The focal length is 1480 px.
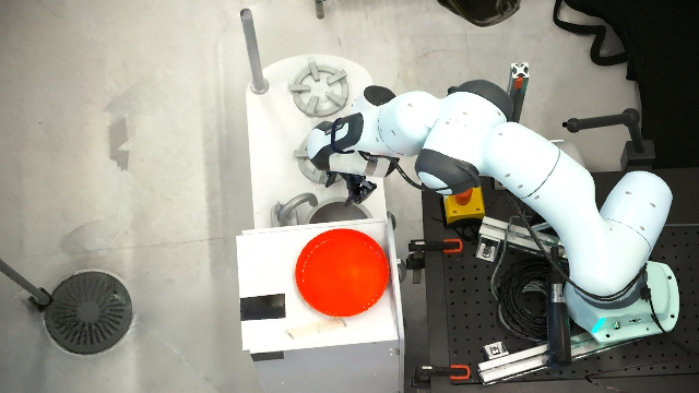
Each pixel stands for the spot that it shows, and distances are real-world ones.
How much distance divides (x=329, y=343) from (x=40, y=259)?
4.048 ft

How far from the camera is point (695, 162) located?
12.405 ft

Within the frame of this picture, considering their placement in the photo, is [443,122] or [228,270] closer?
[443,122]

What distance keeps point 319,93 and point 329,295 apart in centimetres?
72.7

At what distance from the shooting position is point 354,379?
307.0 cm

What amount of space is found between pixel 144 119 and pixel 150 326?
58.0 centimetres

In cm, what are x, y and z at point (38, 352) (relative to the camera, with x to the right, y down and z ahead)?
(-78.0, 39.1, 371.6)

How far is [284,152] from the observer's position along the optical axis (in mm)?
3415

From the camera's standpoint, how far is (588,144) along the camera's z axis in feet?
12.732

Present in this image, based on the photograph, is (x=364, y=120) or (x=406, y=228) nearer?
(x=364, y=120)

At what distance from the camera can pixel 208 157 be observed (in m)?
3.904

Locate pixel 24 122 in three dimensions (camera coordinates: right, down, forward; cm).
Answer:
(-86.9, -19.7, 396.2)

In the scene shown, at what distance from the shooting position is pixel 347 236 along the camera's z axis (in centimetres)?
292.3

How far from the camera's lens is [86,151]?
3.924 metres

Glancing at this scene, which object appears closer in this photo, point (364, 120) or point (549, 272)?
point (364, 120)

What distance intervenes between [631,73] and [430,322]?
124.5cm

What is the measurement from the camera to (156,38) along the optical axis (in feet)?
13.274
